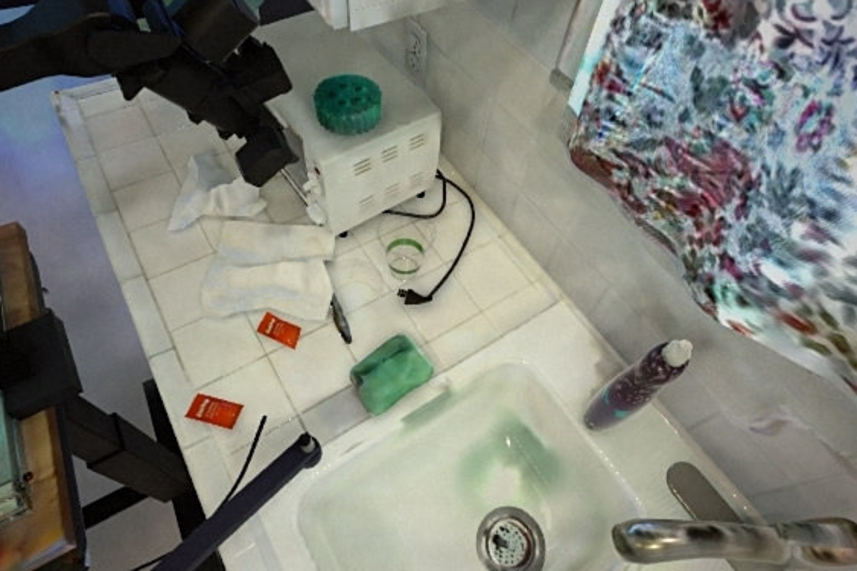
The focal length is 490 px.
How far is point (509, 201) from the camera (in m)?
0.879
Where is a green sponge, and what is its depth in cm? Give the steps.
Position in the image: (375, 379)
Endpoints: (357, 397), (420, 350)
Apparent span = sqrt((420 - 357)^2 + (397 - 350)^2) = 79 px
True span ≈ 11.9 cm
Distance from the camera = focal length * true span / apparent span = 490 * 11.9 / 79 = 73.8 cm
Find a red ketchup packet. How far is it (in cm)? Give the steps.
Position in the image: (283, 332)
Endpoints: (261, 321), (298, 339)
Apparent span = sqrt((298 - 261)^2 + (339 - 321)^2) = 41 px
True span ≈ 6.7 cm
Distance from the camera = focal length * true span / apparent span = 490 * 6.7 / 41 = 80.1 cm
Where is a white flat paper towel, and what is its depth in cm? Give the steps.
Position in the image: (303, 288)
Endpoints: (211, 269), (327, 272)
Apparent span = sqrt((327 - 211)^2 + (272 - 269)^2) = 116 px
True span ≈ 19.6 cm
Distance from the camera = focal length * true span / apparent span = 490 * 19.6 / 116 = 82.8 cm
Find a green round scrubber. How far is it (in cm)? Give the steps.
Position in the image: (338, 93)
Endpoints: (315, 110), (381, 97)
Apparent span = sqrt((381 - 315)^2 + (110 - 97)^2) = 67 px
True span ≈ 10.2 cm
Distance from the camera = focal length * true span / apparent span = 490 * 10.2 / 67 = 74.6 cm
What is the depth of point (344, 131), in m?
0.740
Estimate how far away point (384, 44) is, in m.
1.024
